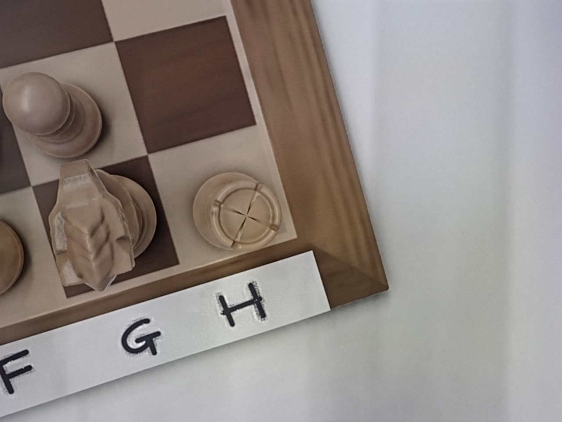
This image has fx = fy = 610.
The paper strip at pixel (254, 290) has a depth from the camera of 21.6 cm.
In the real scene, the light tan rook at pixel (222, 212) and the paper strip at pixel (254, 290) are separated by 6.0 cm, point to point.
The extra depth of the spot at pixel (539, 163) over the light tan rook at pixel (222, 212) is 8.6 cm.
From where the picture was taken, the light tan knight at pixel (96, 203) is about 14.0 cm away.
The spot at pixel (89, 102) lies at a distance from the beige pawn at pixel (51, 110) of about 3.8 cm.
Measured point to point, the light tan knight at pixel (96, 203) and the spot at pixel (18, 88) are 4.1 cm apart.
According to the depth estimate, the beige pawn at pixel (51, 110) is 15.7 cm from the camera.
